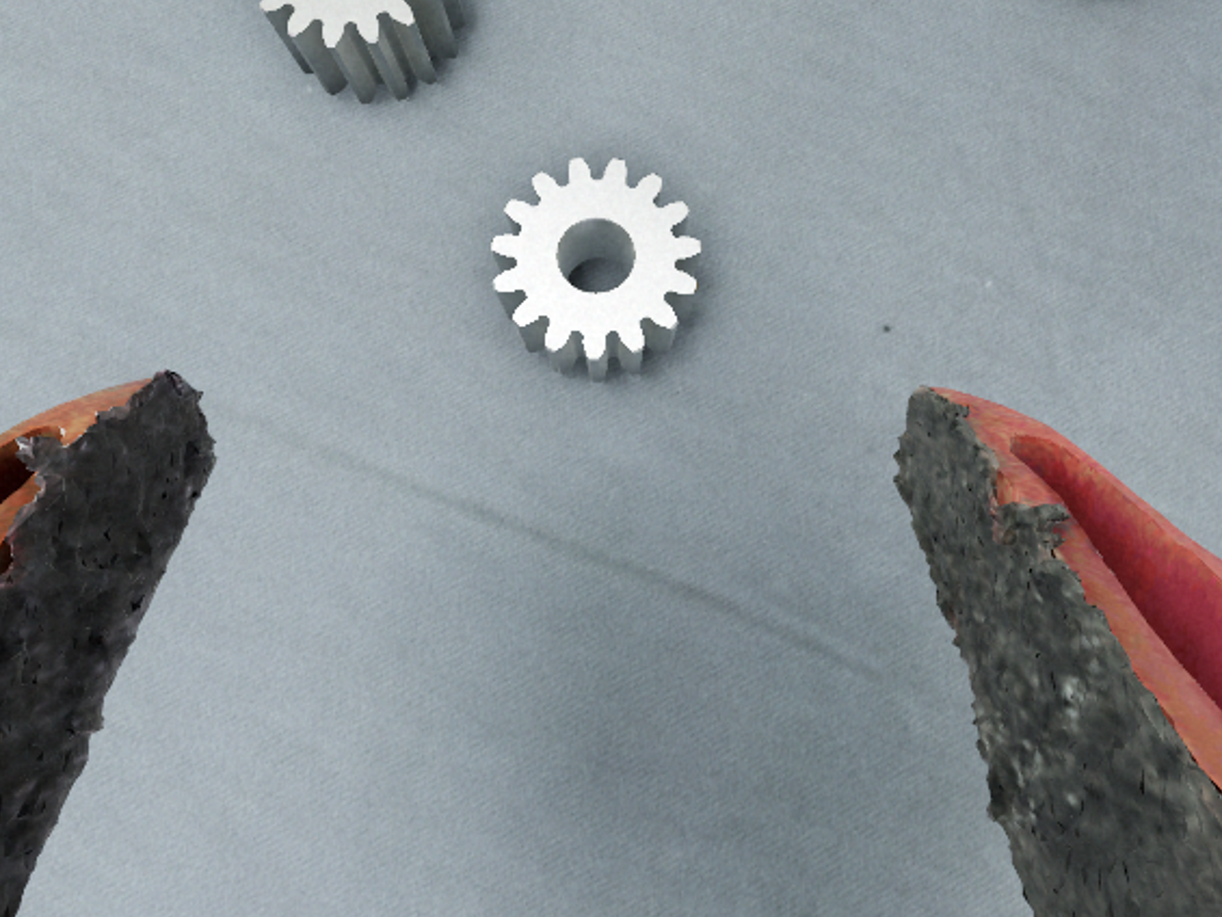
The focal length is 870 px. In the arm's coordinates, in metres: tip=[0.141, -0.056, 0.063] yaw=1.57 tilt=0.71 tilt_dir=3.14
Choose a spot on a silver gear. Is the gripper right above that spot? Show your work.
Silver gear: pixel (556, 230)
Spot straight below the gripper: (594, 501)
Offset right in the picture ≈ -0.007 m
Offset up in the picture ≈ 0.052 m
Picture right, in the arm's axes = (cos(yaw), sin(yaw)) = (cos(1.57), sin(1.57)) = (0.001, 1.000)
Picture up, in the arm's axes = (-sin(yaw), cos(yaw)) = (-1.000, 0.001)
Move = offset right * picture right + offset up * picture up = -0.007 * (0.001, 1.000) + 0.052 * (-1.000, 0.001) = (-0.052, -0.007) m
Target = tip + move = (0.141, -0.056) + (-0.052, -0.007) = (0.089, -0.063) m
Length of the move = sqrt((-0.052)^2 + (-0.007)^2) = 0.052 m
Lined up (within 0.02 m)? 0.052 >= 0.02, so no
